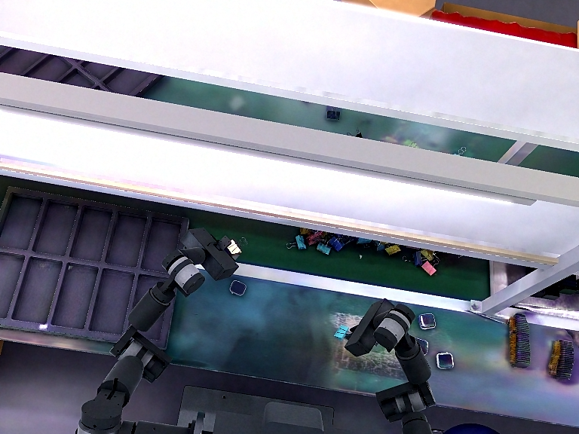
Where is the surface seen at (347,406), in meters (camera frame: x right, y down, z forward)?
(0.240, 0.780, 2.508)

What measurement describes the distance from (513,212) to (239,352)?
34.72 inches

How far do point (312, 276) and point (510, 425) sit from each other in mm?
1280

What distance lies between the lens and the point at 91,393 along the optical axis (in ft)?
7.885

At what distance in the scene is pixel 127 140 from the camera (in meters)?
1.277

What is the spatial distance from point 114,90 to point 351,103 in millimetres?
873

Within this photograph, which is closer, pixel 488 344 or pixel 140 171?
pixel 140 171

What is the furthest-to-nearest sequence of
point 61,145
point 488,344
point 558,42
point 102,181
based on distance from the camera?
point 558,42
point 488,344
point 102,181
point 61,145

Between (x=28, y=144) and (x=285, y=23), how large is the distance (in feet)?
2.098

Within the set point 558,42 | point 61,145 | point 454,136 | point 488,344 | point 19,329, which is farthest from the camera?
point 558,42

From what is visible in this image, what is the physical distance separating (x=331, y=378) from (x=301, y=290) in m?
0.278

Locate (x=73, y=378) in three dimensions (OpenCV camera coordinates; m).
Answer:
(-0.856, 0.641, 2.415)

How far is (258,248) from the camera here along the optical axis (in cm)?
194.4

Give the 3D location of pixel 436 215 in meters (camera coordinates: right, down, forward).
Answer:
(0.343, -0.003, 1.420)

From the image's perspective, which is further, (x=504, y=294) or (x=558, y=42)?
(x=558, y=42)

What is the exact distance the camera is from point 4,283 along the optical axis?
5.835ft

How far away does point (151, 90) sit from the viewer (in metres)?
2.078

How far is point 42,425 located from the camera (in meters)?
2.340

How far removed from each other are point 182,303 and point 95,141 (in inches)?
26.72

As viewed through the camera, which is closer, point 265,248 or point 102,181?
point 102,181

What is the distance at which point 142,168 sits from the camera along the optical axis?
139.5 cm

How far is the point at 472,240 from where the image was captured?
1532 millimetres

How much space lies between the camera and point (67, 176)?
1434 millimetres
